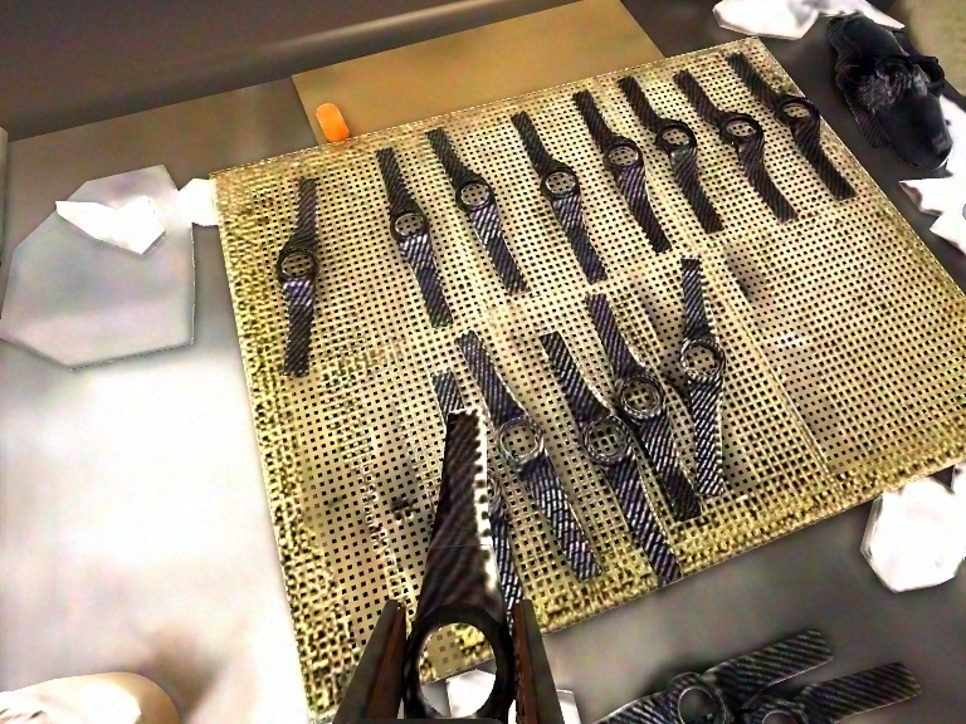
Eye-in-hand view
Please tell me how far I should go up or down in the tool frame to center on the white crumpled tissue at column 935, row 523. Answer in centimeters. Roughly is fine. down by 4
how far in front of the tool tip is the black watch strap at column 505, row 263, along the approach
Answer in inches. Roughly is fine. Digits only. 10
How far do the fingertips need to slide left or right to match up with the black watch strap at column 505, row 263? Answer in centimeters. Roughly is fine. right by 3
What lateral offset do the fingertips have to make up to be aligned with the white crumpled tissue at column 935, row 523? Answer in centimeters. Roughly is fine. right by 35
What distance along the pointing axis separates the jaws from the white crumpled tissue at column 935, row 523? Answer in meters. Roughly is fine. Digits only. 0.17
